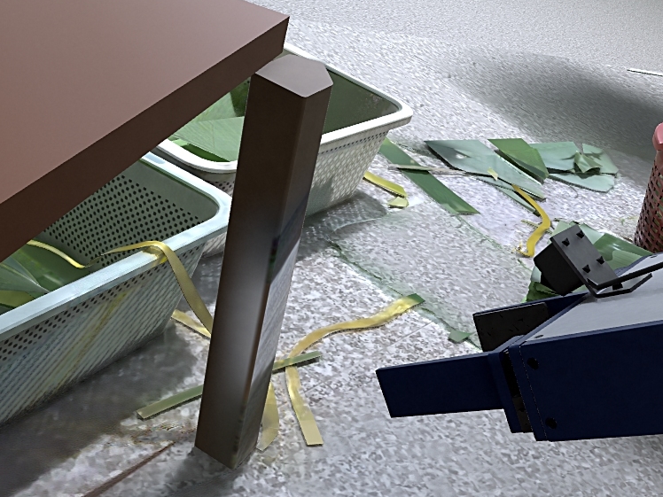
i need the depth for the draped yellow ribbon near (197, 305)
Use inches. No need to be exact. 34
